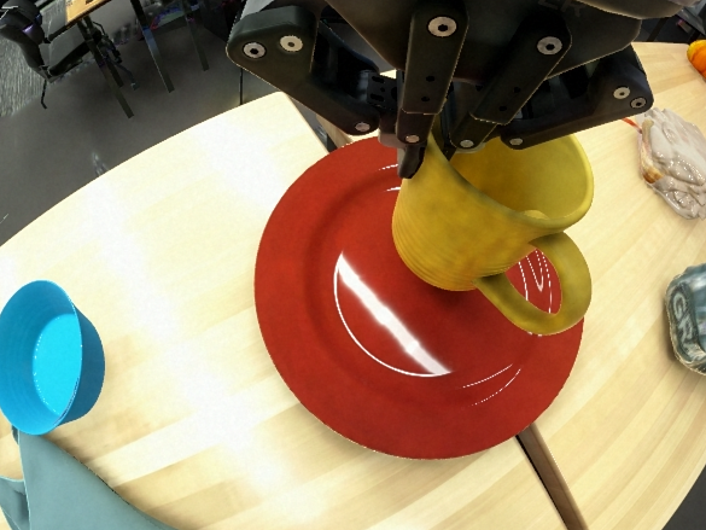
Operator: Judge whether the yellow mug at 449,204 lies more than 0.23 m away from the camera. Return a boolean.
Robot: False
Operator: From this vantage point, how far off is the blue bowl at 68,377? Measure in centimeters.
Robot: 21.0 cm.
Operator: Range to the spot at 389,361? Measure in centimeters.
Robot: 23.2 cm.
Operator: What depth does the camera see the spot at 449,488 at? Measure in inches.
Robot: 8.1 in.
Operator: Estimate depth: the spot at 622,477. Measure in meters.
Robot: 0.203 m.
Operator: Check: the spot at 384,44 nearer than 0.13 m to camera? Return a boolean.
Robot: True
